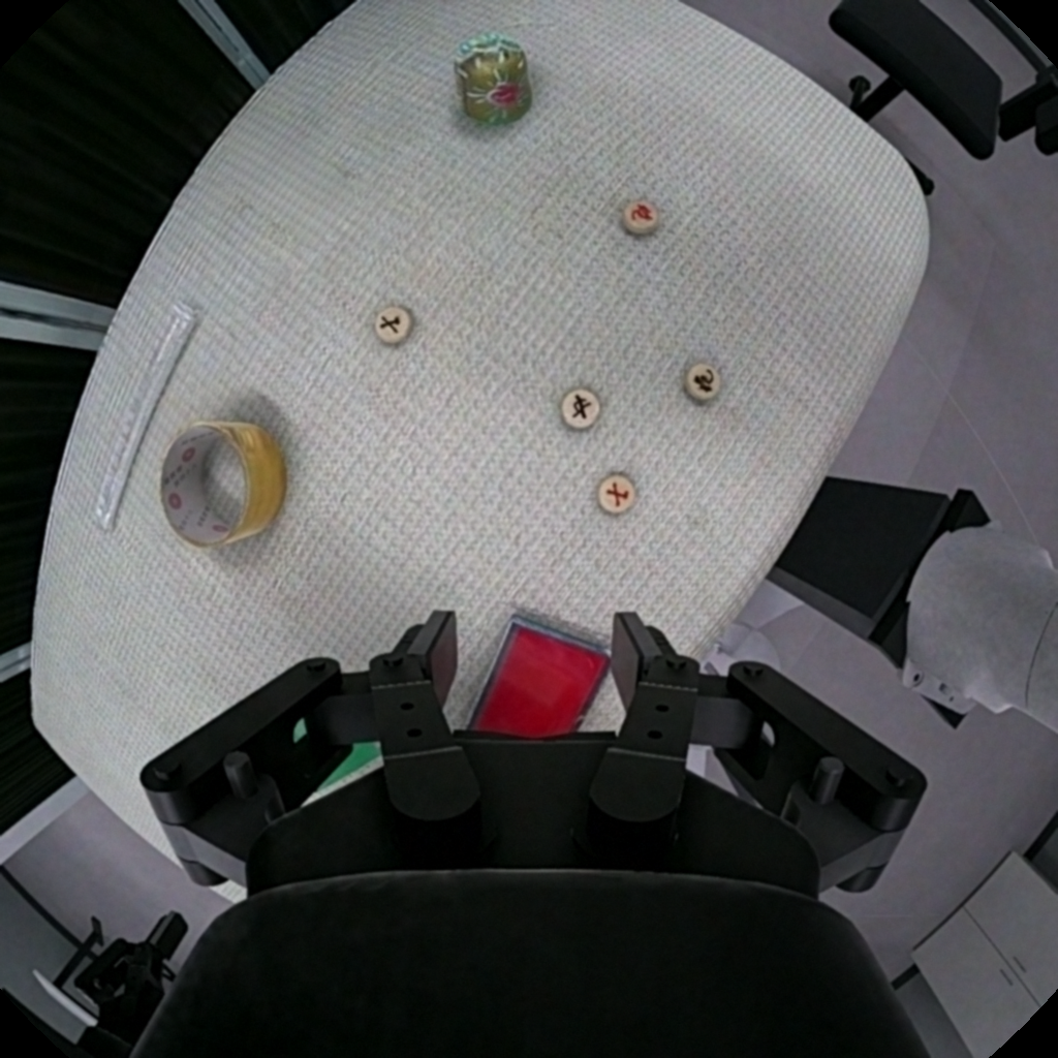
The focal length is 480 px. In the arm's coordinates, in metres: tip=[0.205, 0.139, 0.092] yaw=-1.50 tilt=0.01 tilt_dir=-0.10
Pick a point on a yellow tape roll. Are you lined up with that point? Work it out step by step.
Yellow tape roll: pixel (188, 479)
Spot straight below the gripper: (534, 537)
Error right in the picture: about -0.267 m
Error up in the picture: about 0.045 m
Picture right, in the arm's axes = (cos(yaw), sin(yaw)) = (cos(-1.50), sin(-1.50)) = (0.071, -0.997)
Picture up, in the arm's axes = (-sin(yaw), cos(yaw)) = (0.997, 0.071)
Move = error right * picture right + error up * picture up = -0.267 * (0.071, -0.997) + 0.045 * (0.997, 0.071) = (0.026, 0.269) m
New position = tip + move = (0.205, 0.139) + (0.026, 0.269) = (0.231, 0.408) m
Length of the move = sqrt(0.026^2 + 0.269^2) = 0.270 m
Lined up (within 0.02 m)? 0.270 >= 0.02, so no
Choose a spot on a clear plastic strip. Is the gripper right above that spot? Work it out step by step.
Clear plastic strip: pixel (146, 400)
Spot straight below the gripper: (534, 537)
Error right in the picture: about -0.326 m
Error up in the picture: about 0.113 m
Picture right, in the arm's axes = (cos(yaw), sin(yaw)) = (cos(-1.50), sin(-1.50)) = (0.071, -0.997)
Picture up, in the arm's axes = (-sin(yaw), cos(yaw)) = (0.997, 0.071)
Move = error right * picture right + error up * picture up = -0.326 * (0.071, -0.997) + 0.113 * (0.997, 0.071) = (0.090, 0.333) m
New position = tip + move = (0.205, 0.139) + (0.090, 0.333) = (0.295, 0.472) m
Length of the move = sqrt(0.090^2 + 0.333^2) = 0.345 m
Lined up (within 0.02 m)? 0.345 >= 0.02, so no
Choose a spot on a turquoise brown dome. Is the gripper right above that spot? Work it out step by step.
Turquoise brown dome: pixel (484, 98)
Spot straight below the gripper: (534, 537)
Error right in the picture: about -0.038 m
Error up in the picture: about 0.324 m
Picture right, in the arm's axes = (cos(yaw), sin(yaw)) = (cos(-1.50), sin(-1.50)) = (0.071, -0.997)
Picture up, in the arm's axes = (-sin(yaw), cos(yaw)) = (0.997, 0.071)
Move = error right * picture right + error up * picture up = -0.038 * (0.071, -0.997) + 0.324 * (0.997, 0.071) = (0.320, 0.061) m
New position = tip + move = (0.205, 0.139) + (0.320, 0.061) = (0.525, 0.200) m
Length of the move = sqrt(0.320^2 + 0.061^2) = 0.326 m
Lined up (within 0.02 m)? 0.326 >= 0.02, so no
